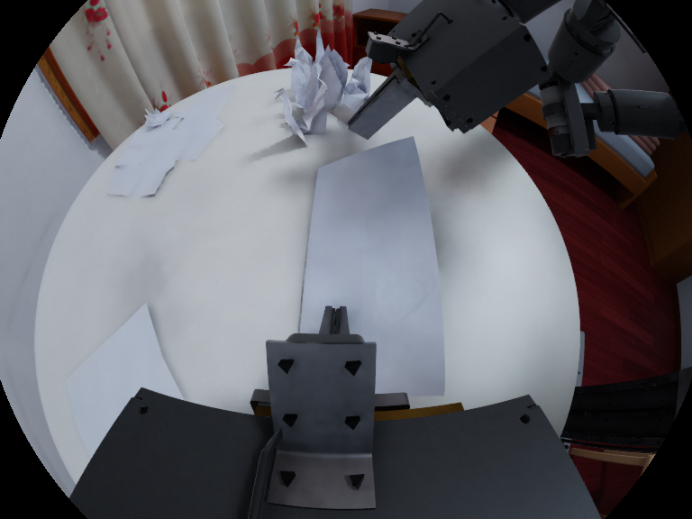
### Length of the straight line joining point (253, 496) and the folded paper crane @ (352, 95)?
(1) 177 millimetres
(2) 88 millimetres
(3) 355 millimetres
(3)

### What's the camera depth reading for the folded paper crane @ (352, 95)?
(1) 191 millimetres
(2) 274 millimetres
(2)

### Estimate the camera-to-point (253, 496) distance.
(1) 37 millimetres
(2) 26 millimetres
(1)

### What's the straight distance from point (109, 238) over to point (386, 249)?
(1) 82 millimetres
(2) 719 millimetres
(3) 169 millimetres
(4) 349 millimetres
(4)

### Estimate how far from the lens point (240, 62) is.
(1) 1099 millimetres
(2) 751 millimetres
(2)

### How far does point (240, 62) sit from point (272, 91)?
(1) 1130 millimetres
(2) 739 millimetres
(2)

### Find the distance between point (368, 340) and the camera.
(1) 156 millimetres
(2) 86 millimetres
(1)

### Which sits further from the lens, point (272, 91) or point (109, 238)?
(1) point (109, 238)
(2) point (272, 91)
(2)

